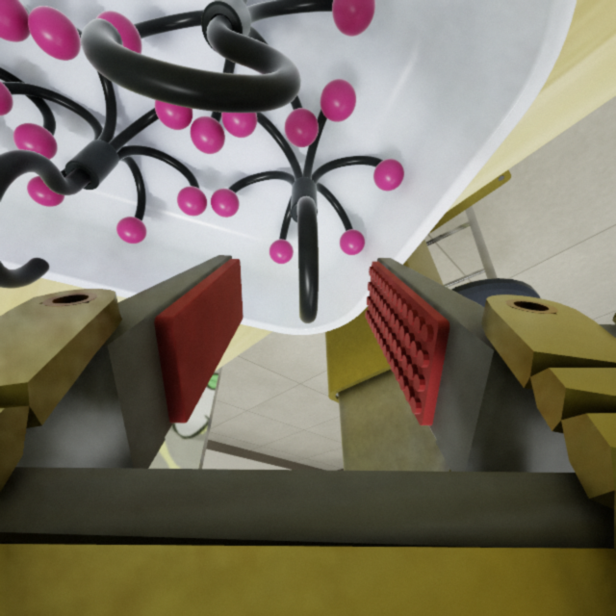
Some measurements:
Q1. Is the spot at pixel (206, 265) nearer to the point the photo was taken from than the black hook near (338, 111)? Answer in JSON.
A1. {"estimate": true}

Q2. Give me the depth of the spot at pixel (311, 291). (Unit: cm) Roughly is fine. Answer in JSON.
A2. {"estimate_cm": 13}

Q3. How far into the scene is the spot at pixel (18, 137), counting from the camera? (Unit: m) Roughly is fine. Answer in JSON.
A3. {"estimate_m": 0.17}

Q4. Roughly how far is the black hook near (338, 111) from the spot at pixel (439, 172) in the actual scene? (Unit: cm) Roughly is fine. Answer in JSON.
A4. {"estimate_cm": 6}

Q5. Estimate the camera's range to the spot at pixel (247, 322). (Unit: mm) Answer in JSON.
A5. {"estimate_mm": 250}

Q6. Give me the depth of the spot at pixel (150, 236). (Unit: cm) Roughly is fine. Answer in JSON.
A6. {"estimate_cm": 26}

